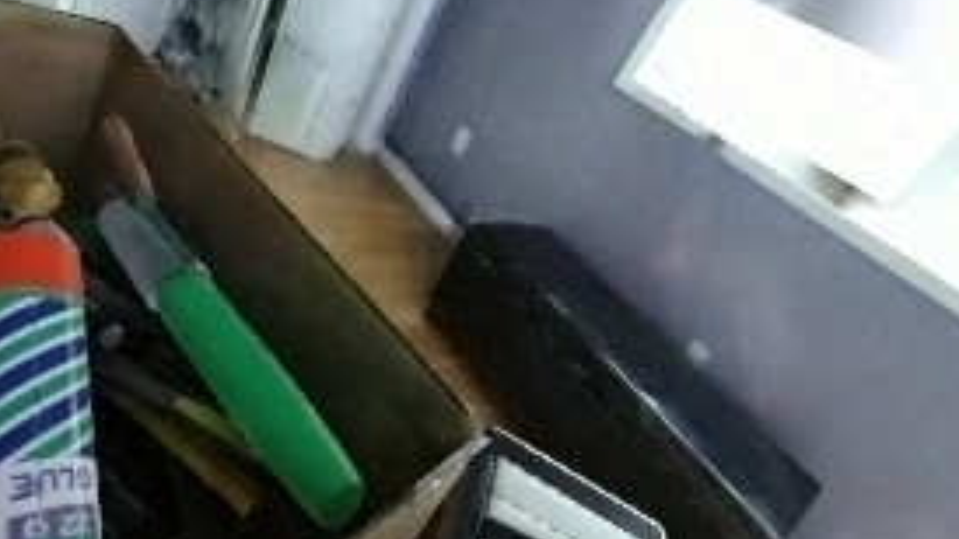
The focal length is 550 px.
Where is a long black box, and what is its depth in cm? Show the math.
Location: (505, 313)
Opposite edges: (547, 451), (675, 346)
Size in pixels = sqrt((675 - 547)^2 + (451 - 346)^2) = 166 px
Actual size ≈ 51.2 cm
Depth = focal length * actual size / size in pixels = 550 * 51.2 / 166 = 169.6 cm
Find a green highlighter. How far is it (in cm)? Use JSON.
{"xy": [208, 323], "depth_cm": 15.0}
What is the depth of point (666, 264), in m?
1.883
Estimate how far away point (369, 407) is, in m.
0.158
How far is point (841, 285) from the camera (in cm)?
154.0
